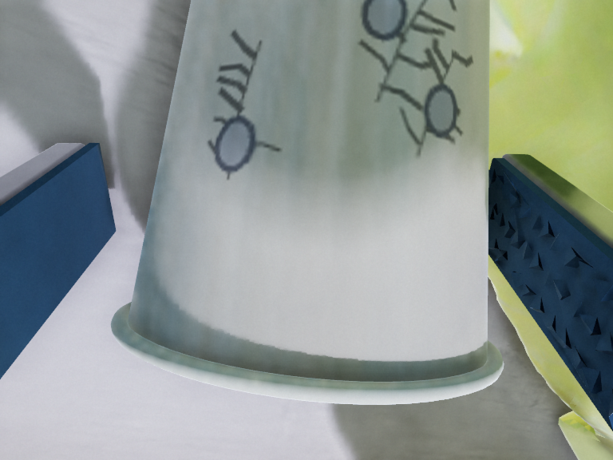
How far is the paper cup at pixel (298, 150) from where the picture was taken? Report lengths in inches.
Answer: roughly 2.4 inches
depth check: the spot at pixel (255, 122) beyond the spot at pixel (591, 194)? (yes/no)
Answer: no
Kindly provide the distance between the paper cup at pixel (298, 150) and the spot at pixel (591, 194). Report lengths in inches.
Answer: roughly 2.9 inches
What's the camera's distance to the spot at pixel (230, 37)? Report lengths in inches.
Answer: roughly 2.6 inches
